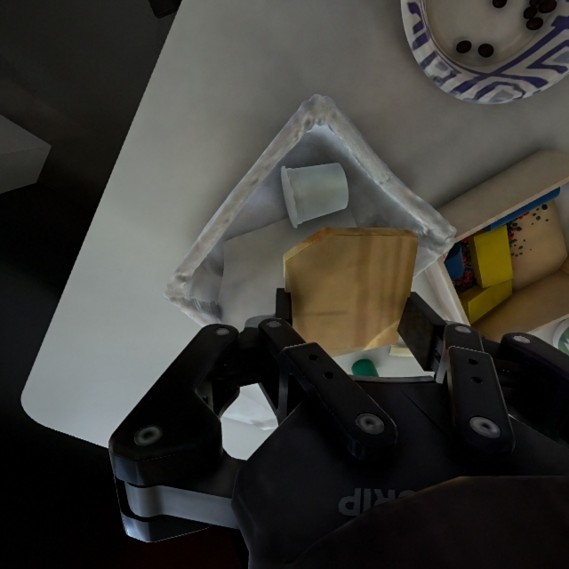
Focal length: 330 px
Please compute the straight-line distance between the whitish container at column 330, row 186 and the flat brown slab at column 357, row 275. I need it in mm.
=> 128 mm
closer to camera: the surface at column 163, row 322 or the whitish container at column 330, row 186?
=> The whitish container at column 330, row 186
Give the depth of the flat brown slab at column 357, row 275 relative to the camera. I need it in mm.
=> 151 mm
